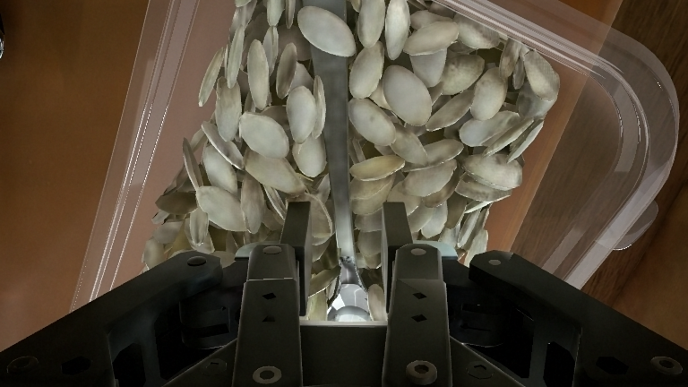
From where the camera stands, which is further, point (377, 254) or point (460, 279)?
point (377, 254)

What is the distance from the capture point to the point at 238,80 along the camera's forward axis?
0.632 feet

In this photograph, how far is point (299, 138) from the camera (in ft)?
0.637

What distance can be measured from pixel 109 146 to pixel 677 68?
404 millimetres

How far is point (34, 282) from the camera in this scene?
298 mm

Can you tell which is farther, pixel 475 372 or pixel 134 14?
pixel 134 14

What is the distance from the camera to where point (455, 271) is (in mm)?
161

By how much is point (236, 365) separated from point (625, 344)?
74 millimetres

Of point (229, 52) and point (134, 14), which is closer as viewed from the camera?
point (229, 52)

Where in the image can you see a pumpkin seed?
[331,33]

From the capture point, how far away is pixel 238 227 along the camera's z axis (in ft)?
0.663

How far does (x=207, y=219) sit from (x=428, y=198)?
7.1 centimetres

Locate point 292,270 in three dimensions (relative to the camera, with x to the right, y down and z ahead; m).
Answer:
(-0.012, 0.019, 0.150)

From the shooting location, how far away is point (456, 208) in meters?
0.208

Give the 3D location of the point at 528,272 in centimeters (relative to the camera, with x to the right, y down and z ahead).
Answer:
(4.4, 1.9, 14.9)

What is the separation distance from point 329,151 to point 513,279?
78 mm

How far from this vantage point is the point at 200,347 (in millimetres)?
156

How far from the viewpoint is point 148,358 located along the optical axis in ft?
0.457
